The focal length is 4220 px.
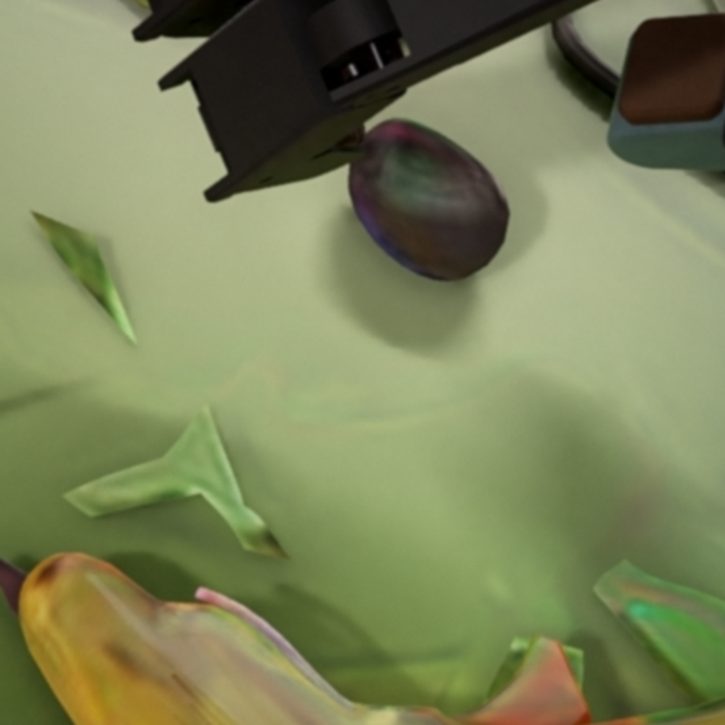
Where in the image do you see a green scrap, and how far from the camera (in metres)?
(705, 624), 0.654 metres

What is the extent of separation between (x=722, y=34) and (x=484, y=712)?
12.4 cm

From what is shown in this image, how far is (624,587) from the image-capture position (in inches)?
25.87

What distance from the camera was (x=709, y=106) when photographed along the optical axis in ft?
2.187

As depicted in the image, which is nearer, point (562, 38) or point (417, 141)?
point (417, 141)

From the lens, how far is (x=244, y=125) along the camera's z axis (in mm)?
622

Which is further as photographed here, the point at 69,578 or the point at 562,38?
the point at 562,38

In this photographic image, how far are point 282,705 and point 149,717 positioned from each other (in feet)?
0.062

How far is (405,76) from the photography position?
1.938ft

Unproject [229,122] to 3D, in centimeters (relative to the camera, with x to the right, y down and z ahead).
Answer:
(-2.0, -3.6, 62.6)

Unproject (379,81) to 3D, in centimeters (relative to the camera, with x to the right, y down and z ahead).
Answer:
(0.2, -3.9, 59.0)

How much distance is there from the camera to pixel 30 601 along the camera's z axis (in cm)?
61.2

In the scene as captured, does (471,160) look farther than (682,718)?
Yes

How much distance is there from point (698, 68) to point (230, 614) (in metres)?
0.126

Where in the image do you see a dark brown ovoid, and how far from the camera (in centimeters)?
(417,173), 69.1 centimeters

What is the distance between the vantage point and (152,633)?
23.78 inches

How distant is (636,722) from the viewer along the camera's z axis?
611mm

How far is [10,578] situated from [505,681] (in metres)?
0.077

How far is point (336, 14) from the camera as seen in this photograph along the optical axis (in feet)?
1.950
